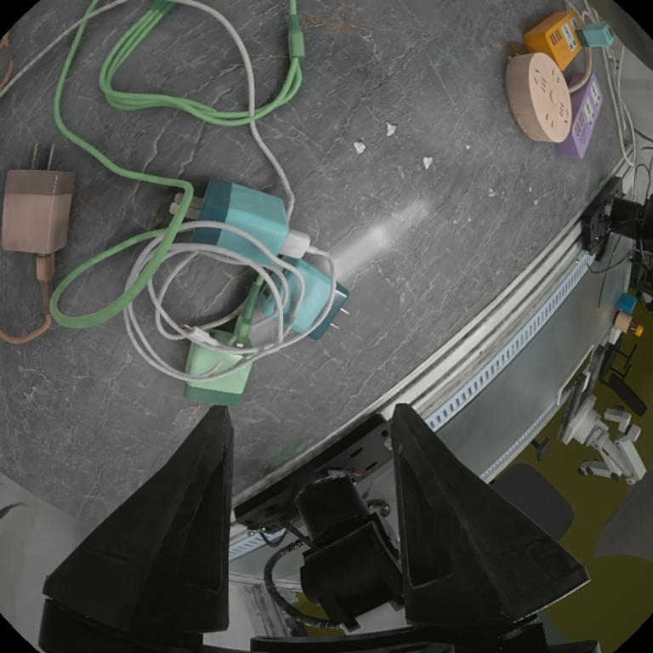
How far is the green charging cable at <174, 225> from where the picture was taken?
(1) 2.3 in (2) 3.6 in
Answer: (2)
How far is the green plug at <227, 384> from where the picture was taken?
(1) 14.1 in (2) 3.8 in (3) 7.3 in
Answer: (3)
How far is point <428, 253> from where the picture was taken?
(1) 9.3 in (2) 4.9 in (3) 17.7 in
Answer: (1)
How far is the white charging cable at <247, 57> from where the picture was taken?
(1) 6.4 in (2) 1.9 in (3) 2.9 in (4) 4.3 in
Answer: (4)
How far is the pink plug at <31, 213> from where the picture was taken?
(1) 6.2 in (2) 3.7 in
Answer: (2)
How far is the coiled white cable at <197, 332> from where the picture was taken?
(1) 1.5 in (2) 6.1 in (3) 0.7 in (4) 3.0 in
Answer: (2)
